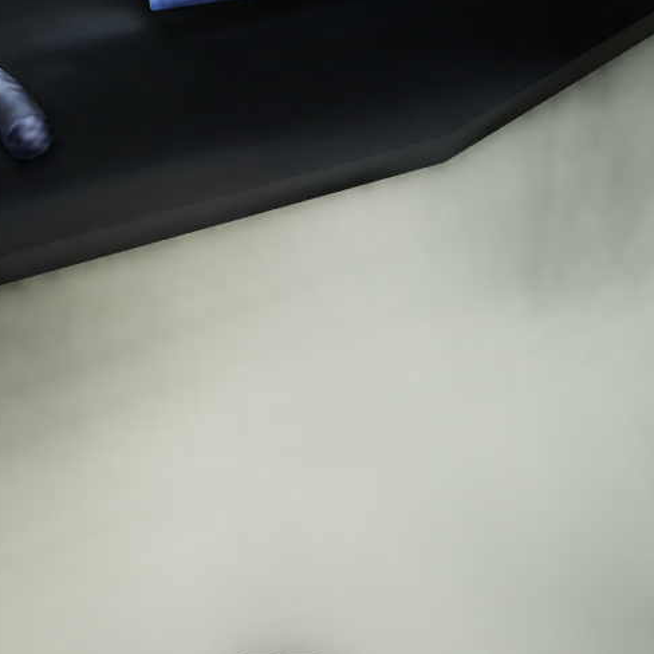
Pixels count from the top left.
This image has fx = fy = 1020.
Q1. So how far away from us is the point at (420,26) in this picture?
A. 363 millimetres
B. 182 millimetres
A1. B.

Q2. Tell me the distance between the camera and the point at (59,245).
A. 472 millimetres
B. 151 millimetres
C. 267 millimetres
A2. B.

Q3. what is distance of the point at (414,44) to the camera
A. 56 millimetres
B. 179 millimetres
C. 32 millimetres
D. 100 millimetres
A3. B.

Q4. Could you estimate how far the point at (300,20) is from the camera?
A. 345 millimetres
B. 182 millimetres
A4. B.

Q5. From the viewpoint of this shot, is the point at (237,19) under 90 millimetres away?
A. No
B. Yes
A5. A.

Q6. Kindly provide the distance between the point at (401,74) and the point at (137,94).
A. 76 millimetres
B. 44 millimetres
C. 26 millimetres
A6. B.

